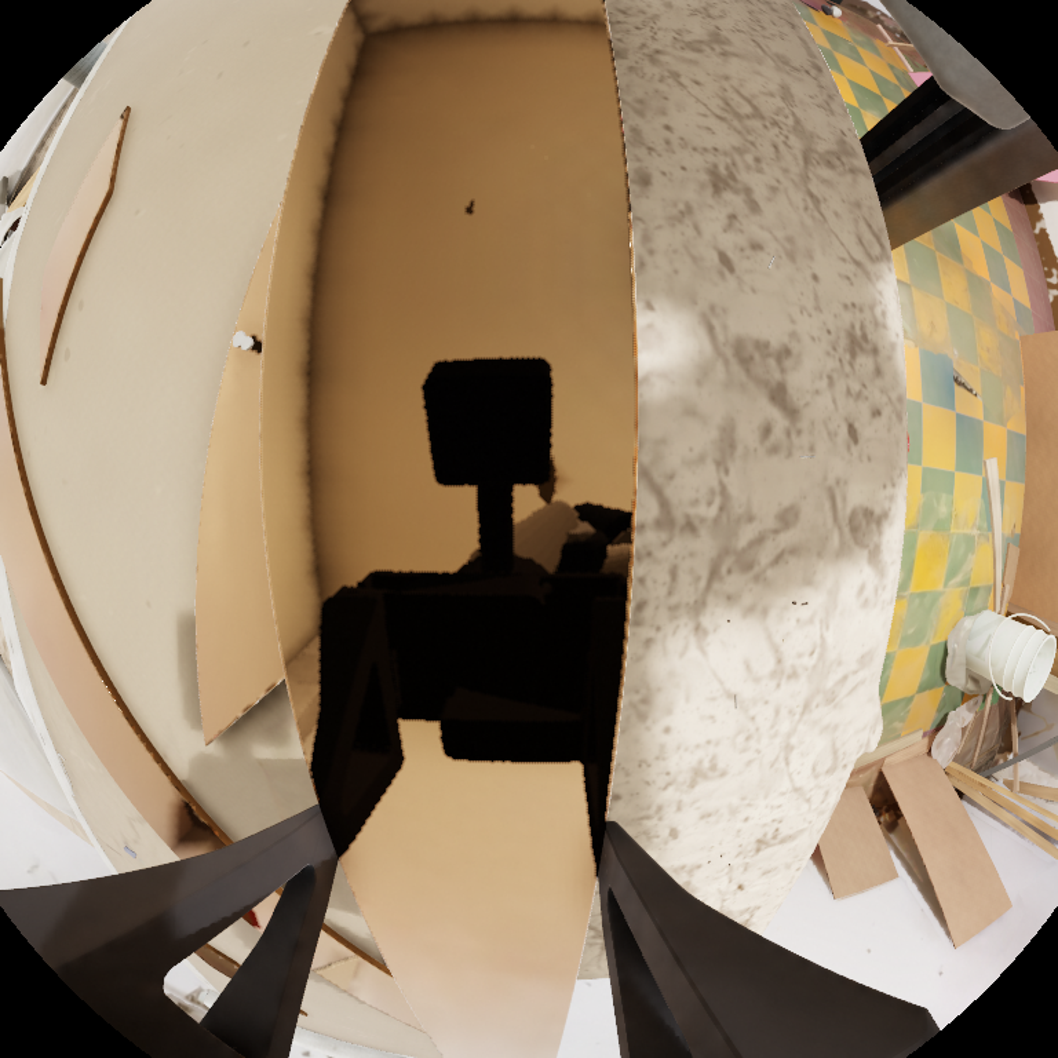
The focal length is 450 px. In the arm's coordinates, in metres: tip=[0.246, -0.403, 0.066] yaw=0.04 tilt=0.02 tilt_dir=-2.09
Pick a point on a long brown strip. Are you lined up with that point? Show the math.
Long brown strip: pixel (72, 656)
Spot straight below the gripper: (482, 729)
Gap right in the picture ≈ -0.205 m
Gap up in the picture ≈ -0.001 m
Picture right, in the arm's axes = (cos(yaw), sin(yaw)) = (cos(0.04), sin(0.04)) = (0.999, 0.040)
Picture up, in the arm's axes = (-sin(yaw), cos(yaw)) = (-0.040, 0.999)
Move = gap right × picture right + gap up × picture up = -0.205 × (0.999, 0.040) + (-0.001) × (-0.040, 0.999) = (-0.205, -0.009) m
Target = tip + move = (0.246, -0.403) + (-0.205, -0.009) = (0.041, -0.412) m
Distance to move = √((-0.205)² + (-0.009)²) = 0.205 m
Lined up (within 0.02 m)? 0.205 ≥ 0.02, so no
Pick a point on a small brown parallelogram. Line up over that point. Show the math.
Small brown parallelogram: pixel (46, 374)
Spot straight below the gripper: (482, 729)
Gap right in the picture ≈ -0.212 m
Gap up in the picture ≈ 0.134 m
Picture right, in the arm's axes = (cos(yaw), sin(yaw)) = (cos(0.04), sin(0.04)) = (0.999, 0.040)
Picture up, in the arm's axes = (-sin(yaw), cos(yaw)) = (-0.040, 0.999)
Move = gap right × picture right + gap up × picture up = -0.212 × (0.999, 0.040) + 0.134 × (-0.040, 0.999) = (-0.217, 0.125) m
Target = tip + move = (0.246, -0.403) + (-0.217, 0.125) = (0.029, -0.278) m
Distance to move = √((-0.217)² + 0.125²) = 0.250 m
Lined up to begin with (within 0.02 m)? 0.250 ≥ 0.02, so no
